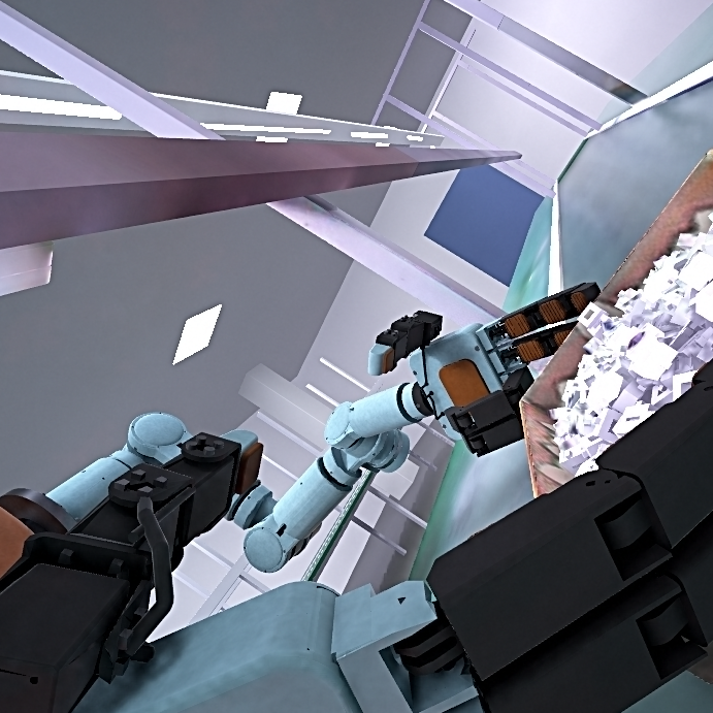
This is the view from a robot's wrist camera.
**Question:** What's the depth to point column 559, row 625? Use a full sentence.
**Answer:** The camera sees point column 559, row 625 at a depth of 10.5 cm.

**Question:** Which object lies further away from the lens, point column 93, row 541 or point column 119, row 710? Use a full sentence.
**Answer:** Looking at point column 93, row 541 and point column 119, row 710, the one further back is point column 93, row 541.

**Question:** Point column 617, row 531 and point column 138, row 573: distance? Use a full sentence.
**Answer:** The vector from point column 617, row 531 to point column 138, row 573 has a length of 11.7 cm.

